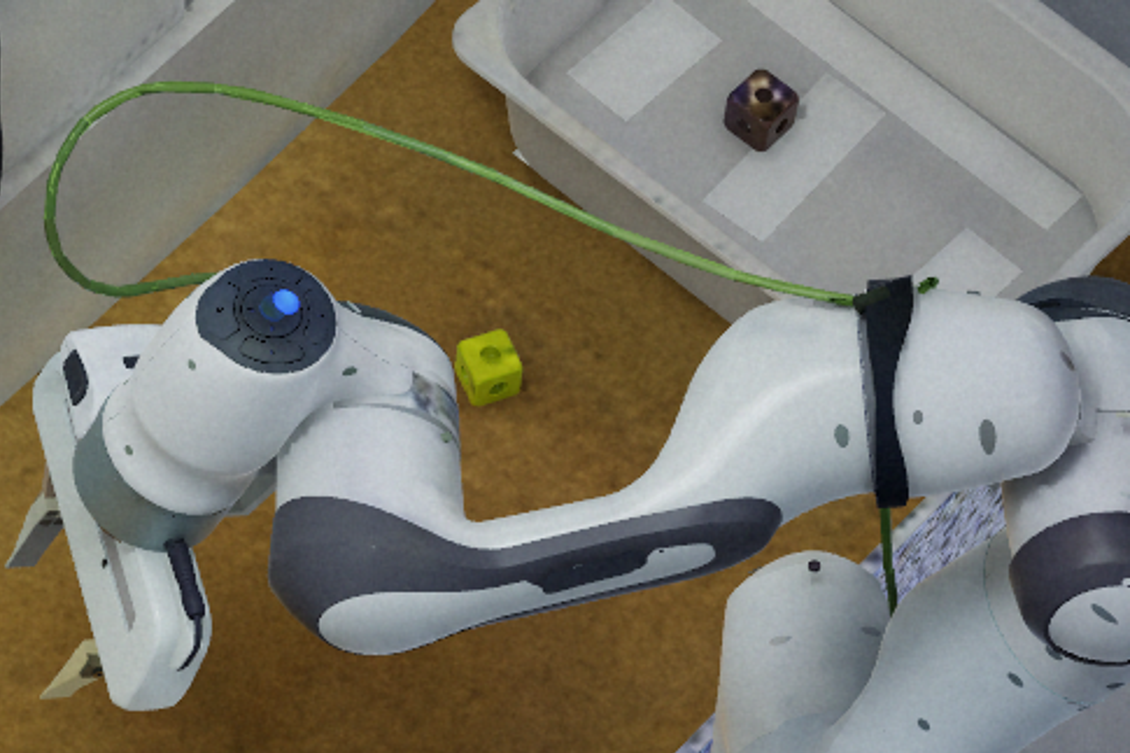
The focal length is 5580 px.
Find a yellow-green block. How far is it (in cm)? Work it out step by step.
Location: (483, 371)
Endpoints: (478, 336), (499, 400)
Size in the image = sqrt((499 - 478)^2 + (400 - 336)^2) = 67 px
Physical size ≈ 4.4 cm
Depth = focal length * physical size / size in the image = 5580 * 4.4 / 67 = 366.4 cm
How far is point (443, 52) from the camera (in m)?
3.675
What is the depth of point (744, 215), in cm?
361.7
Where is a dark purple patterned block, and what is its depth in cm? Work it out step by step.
Location: (767, 99)
Endpoints: (739, 139), (782, 81)
Size in the image = sqrt((782 - 739)^2 + (139 - 81)^2) = 72 px
Physical size ≈ 4.8 cm
Depth = focal length * physical size / size in the image = 5580 * 4.8 / 72 = 372.0 cm
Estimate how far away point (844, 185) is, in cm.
363.3
